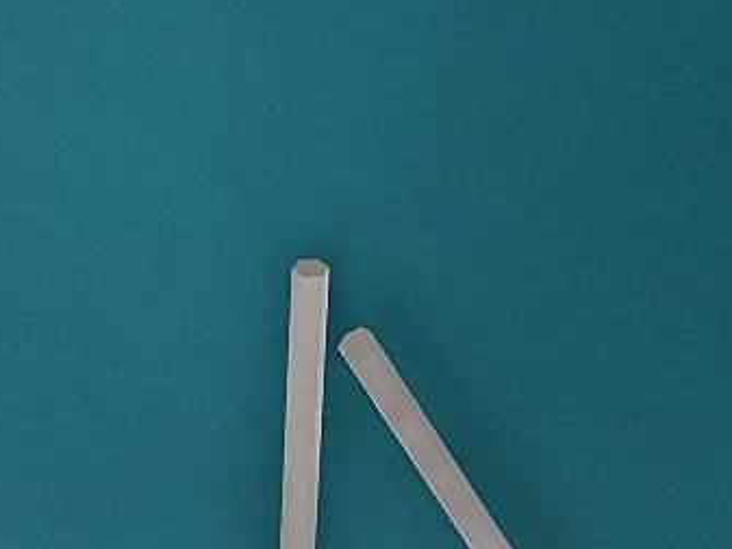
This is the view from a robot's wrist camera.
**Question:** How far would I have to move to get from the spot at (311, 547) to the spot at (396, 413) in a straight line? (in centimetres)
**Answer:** 1.2cm.

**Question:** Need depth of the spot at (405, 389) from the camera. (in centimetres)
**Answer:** 15.2cm.

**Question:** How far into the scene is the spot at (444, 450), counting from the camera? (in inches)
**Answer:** 6.1in.

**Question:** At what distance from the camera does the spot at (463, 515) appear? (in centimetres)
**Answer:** 15.6cm.

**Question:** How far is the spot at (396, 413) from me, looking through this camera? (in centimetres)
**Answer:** 15.2cm.

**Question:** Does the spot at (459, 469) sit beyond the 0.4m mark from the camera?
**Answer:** No.

